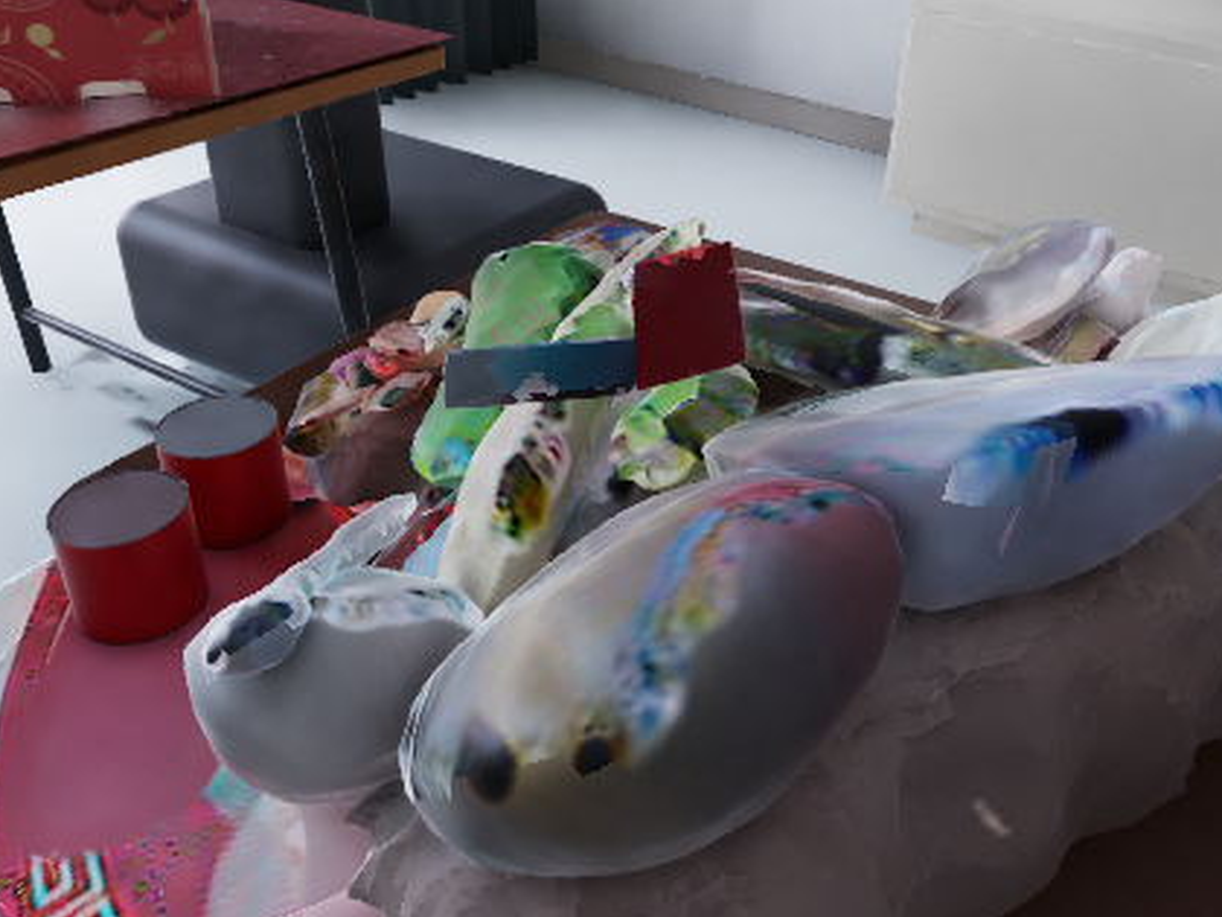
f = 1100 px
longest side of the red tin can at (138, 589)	9.5 centimeters.
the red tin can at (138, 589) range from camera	57.3 centimeters.
